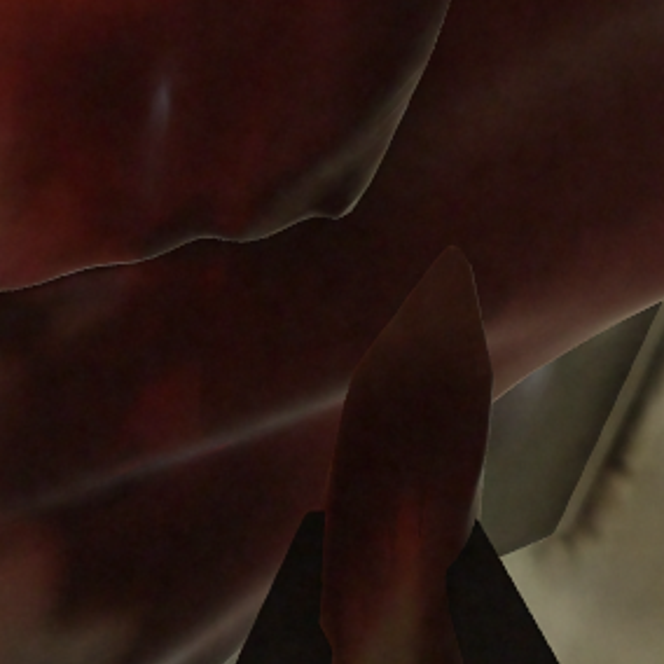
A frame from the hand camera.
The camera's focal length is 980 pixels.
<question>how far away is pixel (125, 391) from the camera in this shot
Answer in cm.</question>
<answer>12.6</answer>
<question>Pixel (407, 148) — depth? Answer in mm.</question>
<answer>139</answer>
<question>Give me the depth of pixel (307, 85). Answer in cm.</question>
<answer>9.9</answer>
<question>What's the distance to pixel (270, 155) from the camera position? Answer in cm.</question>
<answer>9.9</answer>
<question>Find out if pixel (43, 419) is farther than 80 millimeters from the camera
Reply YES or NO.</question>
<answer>YES</answer>
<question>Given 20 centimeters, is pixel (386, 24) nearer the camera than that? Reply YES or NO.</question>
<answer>YES</answer>
